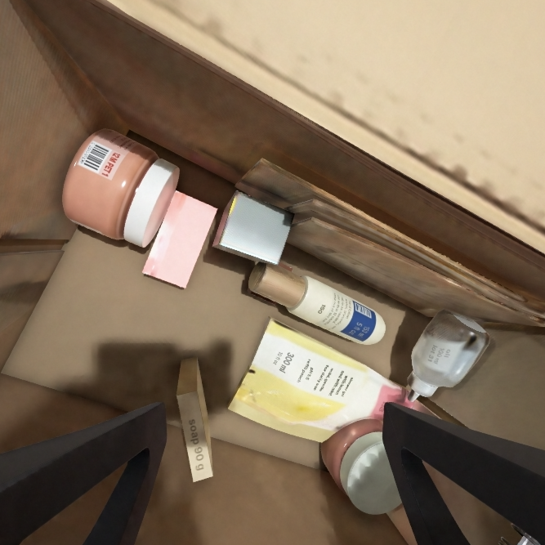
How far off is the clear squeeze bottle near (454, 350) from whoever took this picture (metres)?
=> 0.334 metres
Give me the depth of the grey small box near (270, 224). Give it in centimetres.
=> 26.2 centimetres
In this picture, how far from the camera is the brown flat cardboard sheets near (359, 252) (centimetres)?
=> 27.4 centimetres
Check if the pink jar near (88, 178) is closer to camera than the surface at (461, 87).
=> No
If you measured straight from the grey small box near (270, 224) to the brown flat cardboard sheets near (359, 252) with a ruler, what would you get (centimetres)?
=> 8.0 centimetres
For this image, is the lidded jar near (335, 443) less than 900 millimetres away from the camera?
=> Yes
